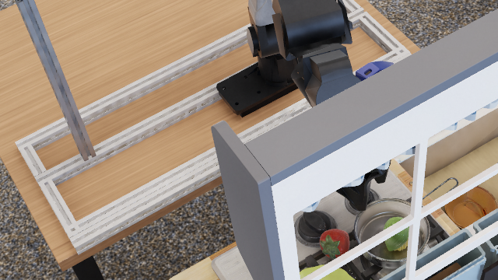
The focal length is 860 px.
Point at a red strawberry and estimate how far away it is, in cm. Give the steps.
Position in the image: (331, 245)
Edges: (320, 243), (349, 243)
Span in the image = 349 − 320 = 29 px
Real span ≈ 3.9 cm
Distance from the camera = focal length × real span / span in the image = 860 × 3.9 / 29 = 115.7 cm
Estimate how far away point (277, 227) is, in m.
0.660
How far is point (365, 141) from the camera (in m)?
0.643
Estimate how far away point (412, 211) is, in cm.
77.0
